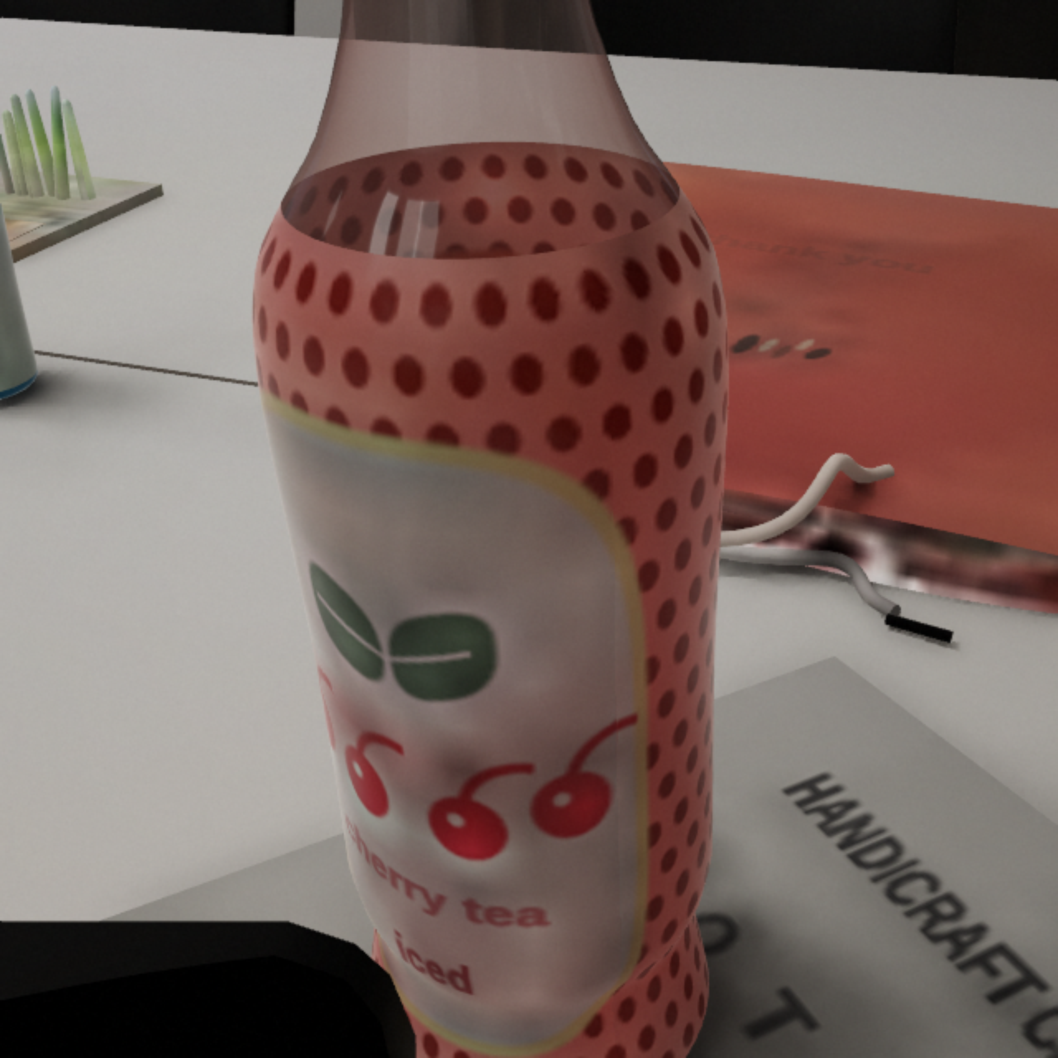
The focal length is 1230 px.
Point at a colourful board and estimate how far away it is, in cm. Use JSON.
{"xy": [58, 212], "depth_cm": 67.7}
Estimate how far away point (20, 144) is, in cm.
68.7
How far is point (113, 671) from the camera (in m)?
0.337
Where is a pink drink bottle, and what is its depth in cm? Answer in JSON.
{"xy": [498, 293], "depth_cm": 13.3}
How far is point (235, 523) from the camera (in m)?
0.405
